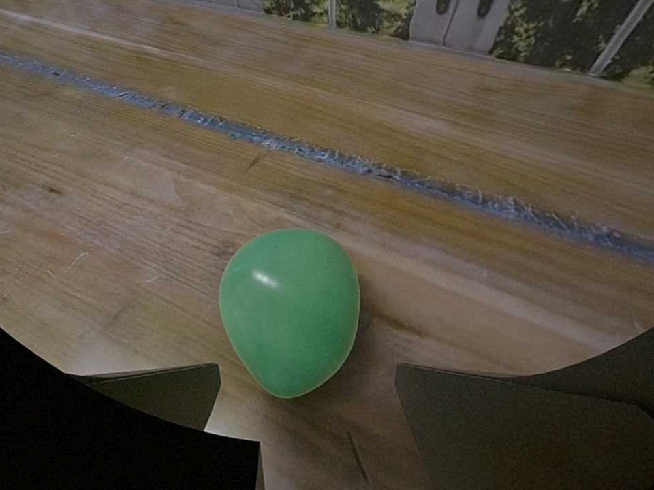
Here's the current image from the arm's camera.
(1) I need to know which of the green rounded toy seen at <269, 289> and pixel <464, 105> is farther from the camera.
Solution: pixel <464, 105>
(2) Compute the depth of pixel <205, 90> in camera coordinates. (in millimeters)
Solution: 311 millimeters
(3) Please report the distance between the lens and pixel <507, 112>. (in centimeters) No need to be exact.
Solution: 30 centimeters
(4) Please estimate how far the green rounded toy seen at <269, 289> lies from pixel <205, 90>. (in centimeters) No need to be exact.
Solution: 30 centimeters
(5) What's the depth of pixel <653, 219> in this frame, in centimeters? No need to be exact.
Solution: 23 centimeters
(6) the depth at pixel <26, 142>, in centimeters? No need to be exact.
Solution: 25 centimeters
